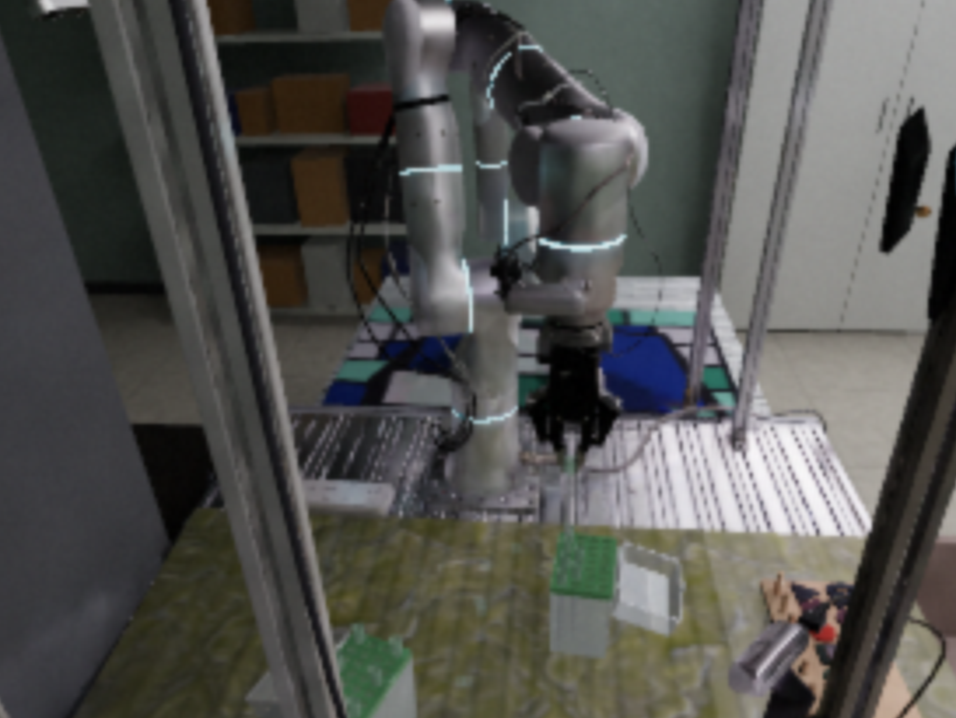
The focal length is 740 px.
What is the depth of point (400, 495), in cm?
143.5
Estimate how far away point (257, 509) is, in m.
0.363
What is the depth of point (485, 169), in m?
2.125
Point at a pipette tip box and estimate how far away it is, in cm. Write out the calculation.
Position in the image: (649, 576)
Opposite edges: (549, 591), (682, 606)
Size in the image = √((682 − 549)² + (606 − 591)²) = 134 px
True size ≈ 19.6 cm
Distance from the camera = focal length × true size ÷ size in the image = 740 × 19.6 ÷ 134 = 108.2 cm
